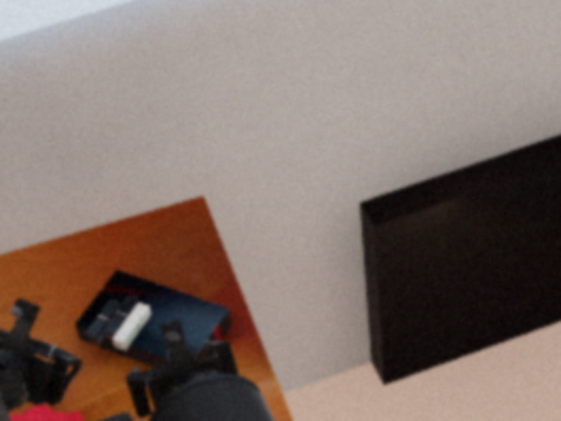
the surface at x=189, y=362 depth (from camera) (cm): 174
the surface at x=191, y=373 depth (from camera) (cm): 172
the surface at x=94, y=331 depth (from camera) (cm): 195
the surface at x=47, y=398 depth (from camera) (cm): 179
